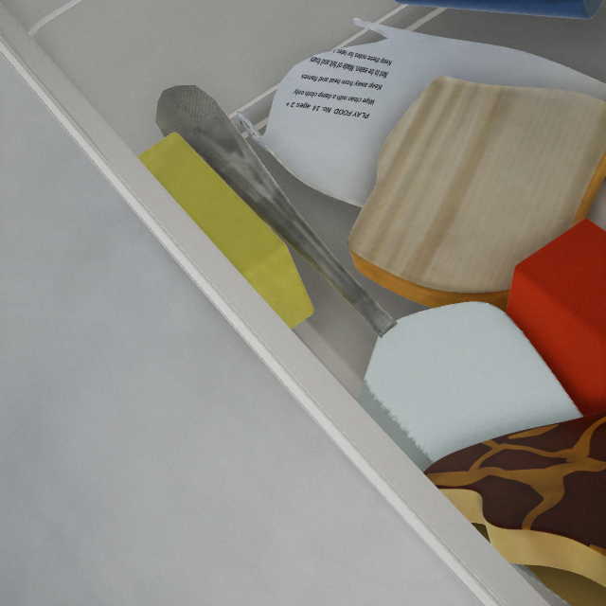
**What is the true 3D distance from the surface at (145, 397) to the surface at (556, 404)?**
It comes to 12 cm.

**What is the true 3D distance from the surface at (561, 239) to the surface at (5, 227)?**
It comes to 18 cm.

**What is the true 3D distance from the surface at (252, 258) to the surface at (329, 464)?**
It comes to 5 cm.

**What is the distance between the camera and the surface at (556, 404)?**
Maybe 41 cm.

**Can you tell how far the surface at (329, 464) is from the camera?**
44 cm.

**Along the viewing direction, how far away is the surface at (5, 227)?**
52 cm from the camera.

**Let me know the depth of the surface at (252, 258).**
Estimated at 44 cm.

**distance from camera to the surface at (145, 397)?**
47 cm or so.

